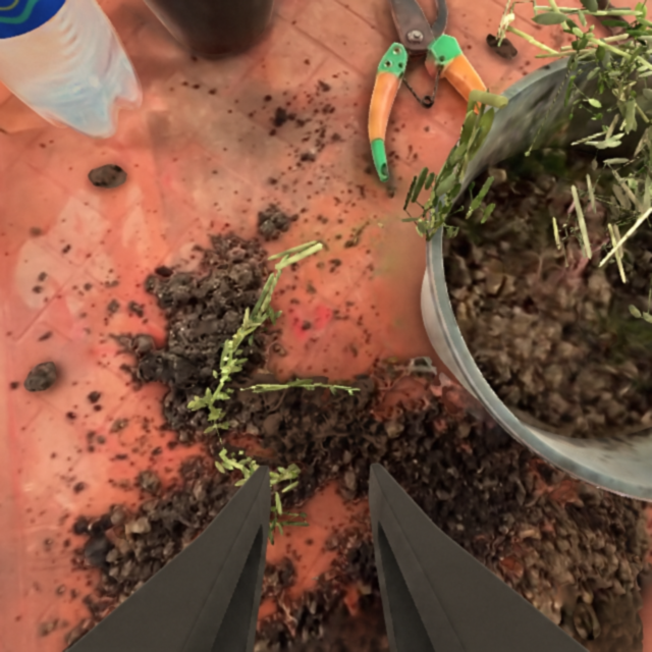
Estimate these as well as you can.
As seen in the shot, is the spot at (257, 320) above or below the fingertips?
Above

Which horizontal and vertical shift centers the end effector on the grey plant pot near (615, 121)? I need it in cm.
14.4cm right, 11.8cm up

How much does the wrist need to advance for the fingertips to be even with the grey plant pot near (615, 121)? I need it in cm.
9.9cm

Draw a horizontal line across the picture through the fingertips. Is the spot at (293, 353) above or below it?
Above

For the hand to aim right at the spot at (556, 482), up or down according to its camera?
Down

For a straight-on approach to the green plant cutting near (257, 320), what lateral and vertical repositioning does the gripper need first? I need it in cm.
4.4cm left, 0.3cm up

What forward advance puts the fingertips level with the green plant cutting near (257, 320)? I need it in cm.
14.5cm

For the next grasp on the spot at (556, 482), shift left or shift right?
Right

